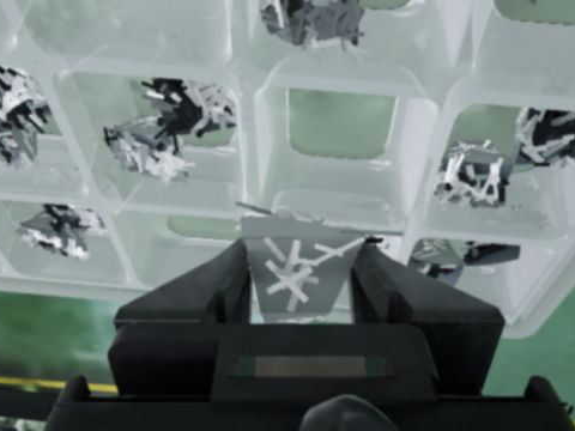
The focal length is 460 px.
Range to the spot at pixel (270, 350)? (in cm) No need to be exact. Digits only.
10
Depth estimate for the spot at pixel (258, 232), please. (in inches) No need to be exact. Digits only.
6
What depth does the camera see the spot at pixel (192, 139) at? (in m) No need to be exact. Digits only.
0.28
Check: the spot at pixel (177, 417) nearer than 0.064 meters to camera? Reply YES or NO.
NO.
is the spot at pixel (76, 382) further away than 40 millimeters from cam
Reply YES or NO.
YES.
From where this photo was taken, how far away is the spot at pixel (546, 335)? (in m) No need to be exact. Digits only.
1.57
